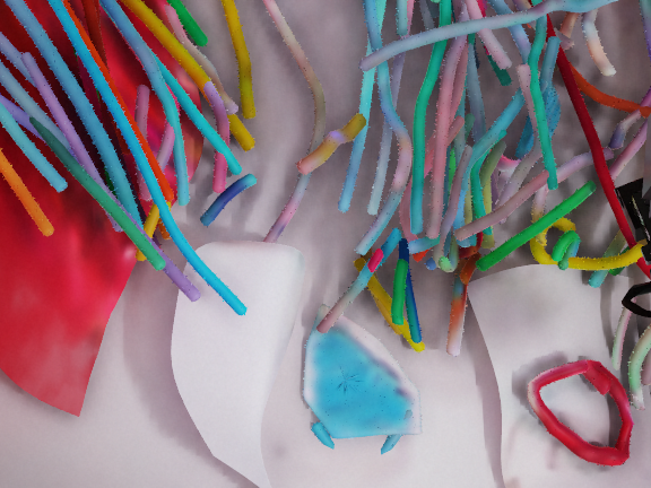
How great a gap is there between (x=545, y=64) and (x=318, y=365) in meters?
0.18

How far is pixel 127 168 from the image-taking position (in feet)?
4.25

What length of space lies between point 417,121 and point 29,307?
20.3 centimetres

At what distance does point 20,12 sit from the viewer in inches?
50.91

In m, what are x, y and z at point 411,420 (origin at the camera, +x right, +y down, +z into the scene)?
(0.041, 0.085, 1.316)

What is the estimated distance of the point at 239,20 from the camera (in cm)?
135.8

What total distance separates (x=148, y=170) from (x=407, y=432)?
0.18 meters

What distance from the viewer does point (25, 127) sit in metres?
1.28

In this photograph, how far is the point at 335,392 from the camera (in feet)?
4.32

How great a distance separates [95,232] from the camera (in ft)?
4.29

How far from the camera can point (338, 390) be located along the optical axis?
4.319ft

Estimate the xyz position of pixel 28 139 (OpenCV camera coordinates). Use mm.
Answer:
(-138, -49, 1272)

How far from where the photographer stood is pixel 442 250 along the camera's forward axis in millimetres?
1293

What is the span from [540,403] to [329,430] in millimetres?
101
